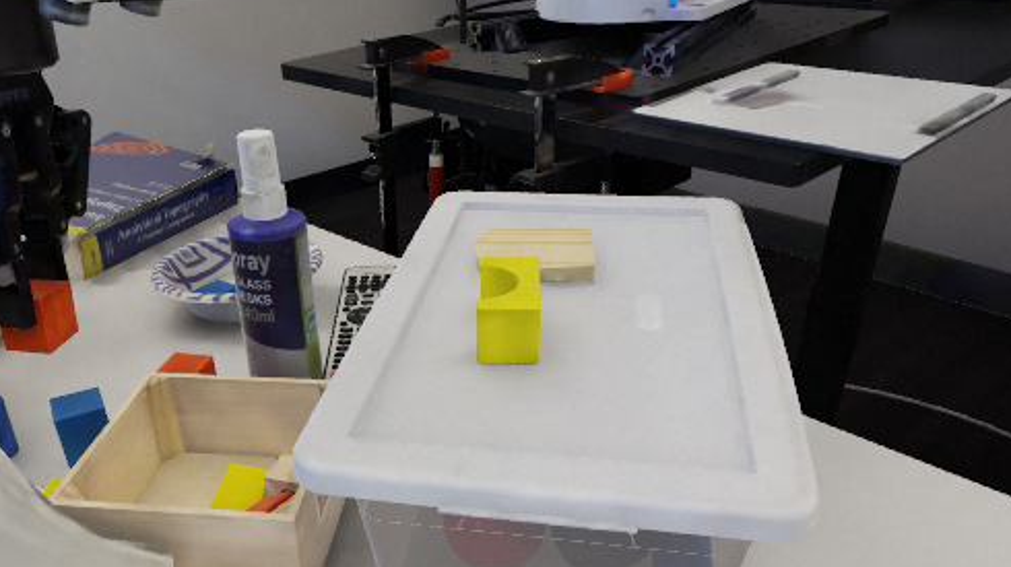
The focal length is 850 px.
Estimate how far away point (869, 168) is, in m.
1.343
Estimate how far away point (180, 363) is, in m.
0.550
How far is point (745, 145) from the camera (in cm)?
58.7
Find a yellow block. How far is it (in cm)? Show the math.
Pixel: (502, 343)
Edge pixels: (476, 309), (540, 309)
Size in pixels = 540 − 476 = 64 px
Physical size ≈ 2.9 cm
Depth = focal length × physical size ÷ size in pixels = 850 × 2.9 ÷ 64 = 38.5 cm
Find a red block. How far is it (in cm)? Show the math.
Pixel: (48, 328)
Edge pixels: (38, 352), (41, 280)
Size in pixels = √((41 − 38)² + (352 − 280)²) = 72 px
Physical size ≈ 4.0 cm
Depth = focal length × physical size ÷ size in pixels = 850 × 4.0 ÷ 72 = 47.2 cm
